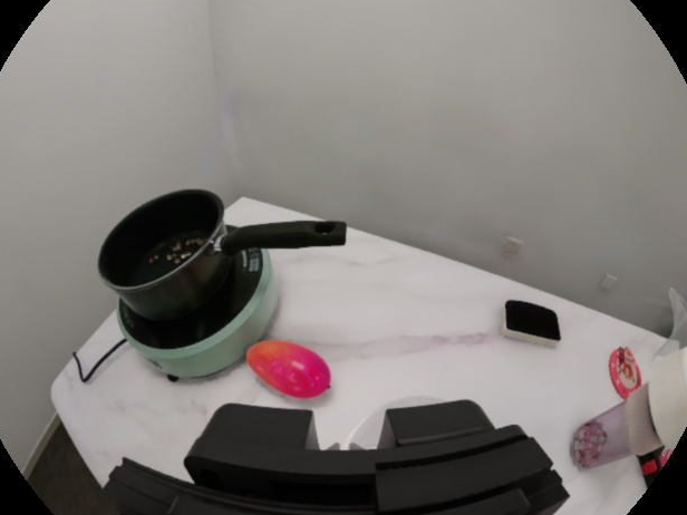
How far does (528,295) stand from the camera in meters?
0.413

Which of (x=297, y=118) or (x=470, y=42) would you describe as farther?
(x=297, y=118)

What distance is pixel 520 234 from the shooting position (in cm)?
105.6

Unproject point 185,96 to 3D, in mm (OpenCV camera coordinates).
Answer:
(-804, -822, 1017)

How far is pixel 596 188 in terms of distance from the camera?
74.1cm

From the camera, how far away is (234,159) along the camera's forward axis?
4.840 feet

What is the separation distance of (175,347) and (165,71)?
4.293 feet

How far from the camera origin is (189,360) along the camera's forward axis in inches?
10.68

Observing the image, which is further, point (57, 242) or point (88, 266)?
point (88, 266)

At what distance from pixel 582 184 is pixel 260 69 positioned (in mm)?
1552

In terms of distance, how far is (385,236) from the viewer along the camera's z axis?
1.409 meters

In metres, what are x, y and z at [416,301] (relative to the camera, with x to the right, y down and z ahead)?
(0.117, 0.070, 0.411)

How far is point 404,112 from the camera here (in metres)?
0.947

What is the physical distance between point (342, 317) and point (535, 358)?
31.8 centimetres

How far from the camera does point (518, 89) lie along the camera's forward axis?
0.691m

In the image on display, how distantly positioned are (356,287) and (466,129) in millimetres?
851

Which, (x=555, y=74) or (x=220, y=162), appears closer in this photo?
(x=555, y=74)
